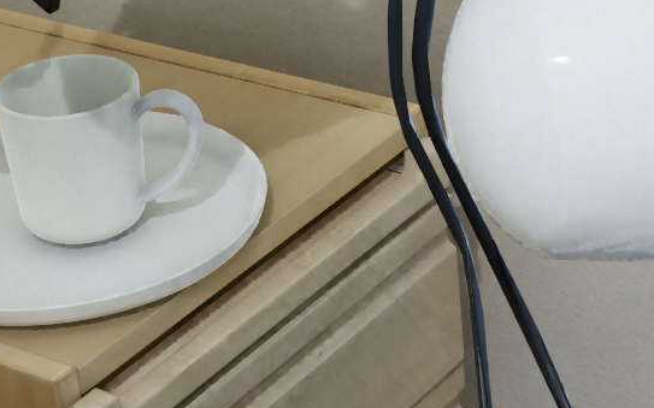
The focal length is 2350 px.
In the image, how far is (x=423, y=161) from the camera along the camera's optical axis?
0.800 meters

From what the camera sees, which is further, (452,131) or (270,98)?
(270,98)

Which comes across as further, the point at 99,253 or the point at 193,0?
the point at 193,0

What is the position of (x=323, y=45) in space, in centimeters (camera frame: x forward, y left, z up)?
(179.9, 0.3, 12.2)

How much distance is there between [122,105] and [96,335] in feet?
0.474

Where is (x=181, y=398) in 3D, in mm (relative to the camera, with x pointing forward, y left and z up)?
(1427, 88, -118)

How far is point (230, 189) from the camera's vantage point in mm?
1535

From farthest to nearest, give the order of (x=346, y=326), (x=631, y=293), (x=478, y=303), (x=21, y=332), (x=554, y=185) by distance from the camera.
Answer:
(x=631, y=293)
(x=346, y=326)
(x=21, y=332)
(x=478, y=303)
(x=554, y=185)

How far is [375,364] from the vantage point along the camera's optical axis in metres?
1.607

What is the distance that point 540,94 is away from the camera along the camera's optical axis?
0.677 meters

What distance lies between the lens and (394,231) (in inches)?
63.22

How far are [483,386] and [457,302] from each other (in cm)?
88.1

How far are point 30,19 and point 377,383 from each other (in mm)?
425

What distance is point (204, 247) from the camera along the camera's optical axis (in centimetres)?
147.1

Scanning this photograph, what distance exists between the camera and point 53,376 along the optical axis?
1.362m

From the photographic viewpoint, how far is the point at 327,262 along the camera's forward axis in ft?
5.017

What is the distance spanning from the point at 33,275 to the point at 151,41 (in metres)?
0.484
